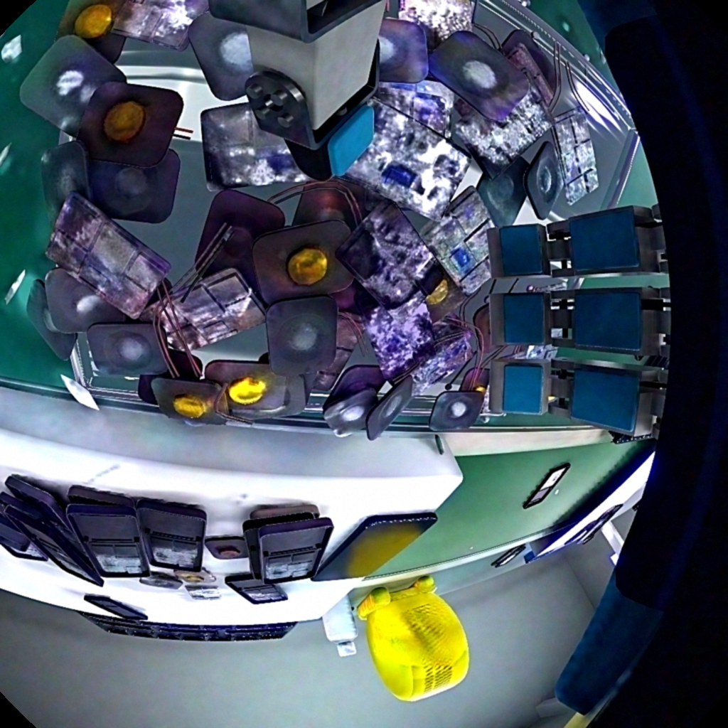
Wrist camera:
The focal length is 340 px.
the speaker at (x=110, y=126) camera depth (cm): 8.8
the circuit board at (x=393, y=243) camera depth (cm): 16.5
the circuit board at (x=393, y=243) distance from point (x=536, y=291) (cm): 12.2
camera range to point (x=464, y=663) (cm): 49.9
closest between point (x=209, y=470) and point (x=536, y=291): point (x=209, y=470)
